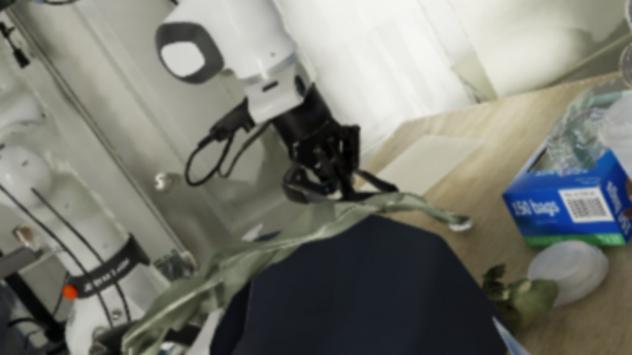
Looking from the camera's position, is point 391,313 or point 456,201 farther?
point 456,201

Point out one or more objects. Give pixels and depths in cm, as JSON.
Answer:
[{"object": "grey-green cloth", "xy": [223, 273], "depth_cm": 67.6}]

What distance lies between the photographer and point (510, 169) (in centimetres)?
123.3

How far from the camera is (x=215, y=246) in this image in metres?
2.216

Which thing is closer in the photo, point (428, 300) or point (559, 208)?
point (428, 300)

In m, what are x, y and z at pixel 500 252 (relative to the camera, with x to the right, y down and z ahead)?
(0.217, 0.088, 1.067)

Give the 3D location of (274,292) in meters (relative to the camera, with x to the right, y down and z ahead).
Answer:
(-0.039, 0.107, 0.855)

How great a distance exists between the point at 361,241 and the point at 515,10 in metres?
0.860

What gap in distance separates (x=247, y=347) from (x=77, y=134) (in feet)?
4.454

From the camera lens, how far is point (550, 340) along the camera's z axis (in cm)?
87.7

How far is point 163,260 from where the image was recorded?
1.775 m

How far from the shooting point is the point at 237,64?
112.6 cm

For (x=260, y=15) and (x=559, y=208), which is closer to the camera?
(x=559, y=208)

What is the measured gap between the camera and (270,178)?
85.91 inches

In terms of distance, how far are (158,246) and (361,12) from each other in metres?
0.721

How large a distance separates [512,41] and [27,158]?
0.816 m

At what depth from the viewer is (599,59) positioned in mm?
1595

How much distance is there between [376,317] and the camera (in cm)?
79.3
